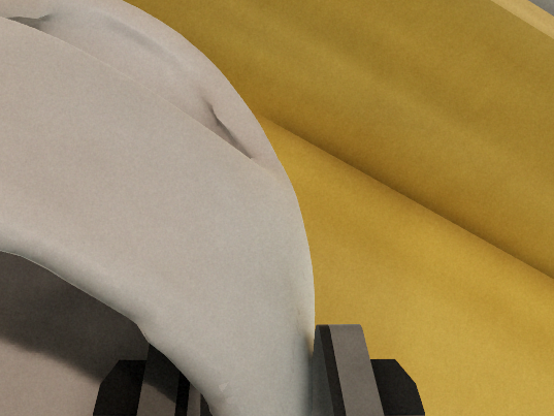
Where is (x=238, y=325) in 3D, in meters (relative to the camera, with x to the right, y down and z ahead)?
(-0.005, 0.014, 0.079)

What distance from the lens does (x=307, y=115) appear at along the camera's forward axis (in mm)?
240

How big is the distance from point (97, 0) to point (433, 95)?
0.11 metres

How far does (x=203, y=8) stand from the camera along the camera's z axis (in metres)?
0.22

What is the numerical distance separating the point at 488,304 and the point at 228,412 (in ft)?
0.62

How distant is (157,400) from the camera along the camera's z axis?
0.292 feet

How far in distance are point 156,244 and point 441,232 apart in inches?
7.61

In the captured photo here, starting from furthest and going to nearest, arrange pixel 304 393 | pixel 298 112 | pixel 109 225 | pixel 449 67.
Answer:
pixel 298 112 → pixel 449 67 → pixel 304 393 → pixel 109 225

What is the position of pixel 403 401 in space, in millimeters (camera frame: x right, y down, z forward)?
(18, 27, 96)

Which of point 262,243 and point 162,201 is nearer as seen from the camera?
point 162,201

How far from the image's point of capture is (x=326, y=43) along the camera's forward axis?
8.60 inches

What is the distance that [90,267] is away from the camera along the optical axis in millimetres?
68

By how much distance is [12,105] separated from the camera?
0.09m

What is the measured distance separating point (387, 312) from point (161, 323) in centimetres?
15.7

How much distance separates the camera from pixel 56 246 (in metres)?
0.07

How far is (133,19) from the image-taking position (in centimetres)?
17.3

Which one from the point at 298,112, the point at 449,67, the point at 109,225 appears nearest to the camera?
the point at 109,225

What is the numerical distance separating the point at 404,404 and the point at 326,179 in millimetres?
151

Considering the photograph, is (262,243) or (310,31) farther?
(310,31)

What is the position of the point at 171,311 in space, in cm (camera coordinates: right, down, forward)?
(-1.1, 1.1, 7.1)

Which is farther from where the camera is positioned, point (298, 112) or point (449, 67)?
point (298, 112)

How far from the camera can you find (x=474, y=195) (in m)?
0.25

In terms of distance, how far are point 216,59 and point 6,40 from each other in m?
0.12
